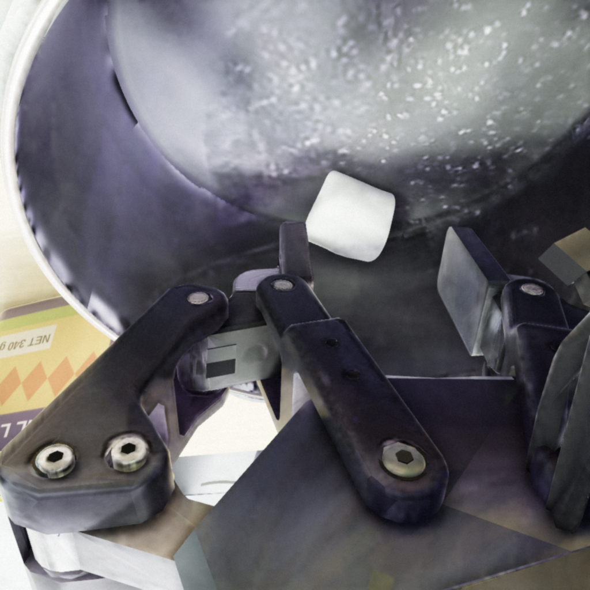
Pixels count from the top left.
1. Going 36mm along the direction the fingers point: short of the point at x=458, y=4 still?
Nope
2. Sideways, where's the point at x=458, y=4 compared to the fingertips?
22mm right
3. how much to move the arm left or right and up or down so it lines up with the point at x=582, y=15
58mm right, 63mm up
4. Quick one: fingertip distance to the point at x=563, y=34?
83mm
